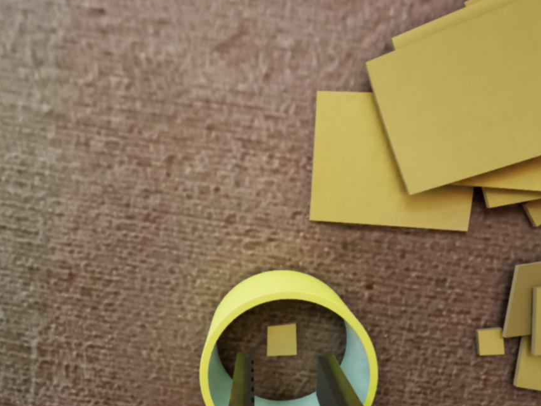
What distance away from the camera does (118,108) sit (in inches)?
4.09

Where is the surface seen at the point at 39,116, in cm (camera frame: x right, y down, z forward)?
(-12.8, -4.8, 9.9)

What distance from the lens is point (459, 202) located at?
12.5 centimetres

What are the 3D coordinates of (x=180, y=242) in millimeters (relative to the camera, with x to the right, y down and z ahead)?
(-53, 22, 113)

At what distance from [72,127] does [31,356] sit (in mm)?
137

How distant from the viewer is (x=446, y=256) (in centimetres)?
12.9

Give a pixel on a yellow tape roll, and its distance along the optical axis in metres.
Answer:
(214, 383), 0.103 metres

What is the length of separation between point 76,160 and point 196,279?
94 mm

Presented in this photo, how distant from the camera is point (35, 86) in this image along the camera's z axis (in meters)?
0.098

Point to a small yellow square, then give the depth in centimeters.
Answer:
(492, 340), 13.3 centimeters

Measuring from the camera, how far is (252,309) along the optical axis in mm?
120

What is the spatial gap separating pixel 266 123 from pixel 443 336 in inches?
6.26

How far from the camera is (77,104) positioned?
3.98 inches

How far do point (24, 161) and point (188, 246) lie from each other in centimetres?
10.2

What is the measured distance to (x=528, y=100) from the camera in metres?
0.108

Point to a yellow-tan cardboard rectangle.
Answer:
[517, 309]

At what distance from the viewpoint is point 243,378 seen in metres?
0.084
